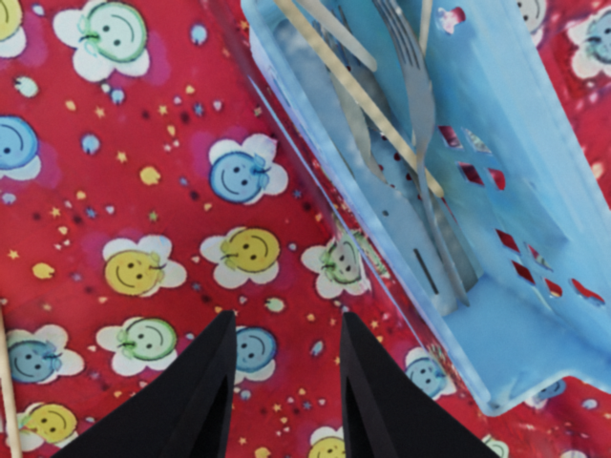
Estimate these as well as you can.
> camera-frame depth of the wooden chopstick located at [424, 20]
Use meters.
0.156 meters
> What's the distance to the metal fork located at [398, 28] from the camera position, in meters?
0.176 meters
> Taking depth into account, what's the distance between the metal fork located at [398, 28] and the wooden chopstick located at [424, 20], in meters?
0.021 meters
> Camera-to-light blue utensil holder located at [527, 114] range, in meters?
0.140 meters
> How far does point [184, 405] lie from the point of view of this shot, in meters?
0.065 meters
